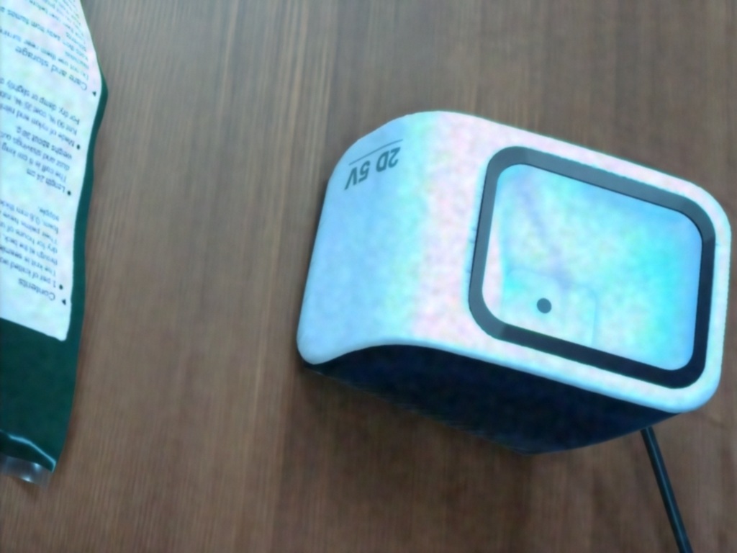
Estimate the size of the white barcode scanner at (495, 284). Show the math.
True span ≈ 14.0 cm
Edges: (316, 234), (722, 349)
Span in the image = sqrt((722 - 316)^2 + (349 - 234)^2) = 422 px
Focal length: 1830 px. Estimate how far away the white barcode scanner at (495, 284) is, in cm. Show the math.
Distance from the camera = focal length * true span / span in the image = 1830 * 14.0 / 422 = 60.7 cm
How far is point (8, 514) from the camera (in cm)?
52.9
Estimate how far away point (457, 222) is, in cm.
58.8
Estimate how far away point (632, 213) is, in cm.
61.9
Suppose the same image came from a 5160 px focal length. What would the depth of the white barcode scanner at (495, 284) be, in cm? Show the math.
Distance from the camera = focal length * true span / span in the image = 5160 * 14.0 / 422 = 171.2 cm
